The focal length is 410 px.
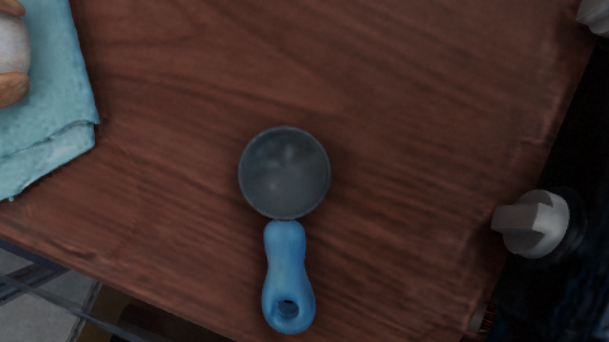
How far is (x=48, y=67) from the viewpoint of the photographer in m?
0.164

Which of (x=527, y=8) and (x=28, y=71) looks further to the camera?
(x=527, y=8)

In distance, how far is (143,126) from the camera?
0.177m

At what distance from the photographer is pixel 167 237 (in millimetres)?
177

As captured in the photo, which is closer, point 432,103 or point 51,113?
point 51,113

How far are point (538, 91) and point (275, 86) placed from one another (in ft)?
0.371

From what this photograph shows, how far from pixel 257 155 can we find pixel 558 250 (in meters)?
0.118

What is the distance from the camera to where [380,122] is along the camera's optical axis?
0.188 m

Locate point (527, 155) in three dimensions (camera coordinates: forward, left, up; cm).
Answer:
(19.5, -9.5, 0.6)

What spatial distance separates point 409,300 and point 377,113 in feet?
0.276

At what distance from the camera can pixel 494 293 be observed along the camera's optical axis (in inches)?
7.50

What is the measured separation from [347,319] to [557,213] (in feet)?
0.299

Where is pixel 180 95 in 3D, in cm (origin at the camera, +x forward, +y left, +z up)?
(17.8, 5.5, 3.3)

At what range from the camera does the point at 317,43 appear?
18.5cm

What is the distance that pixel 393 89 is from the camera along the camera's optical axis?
0.189 m

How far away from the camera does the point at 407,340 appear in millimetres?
189
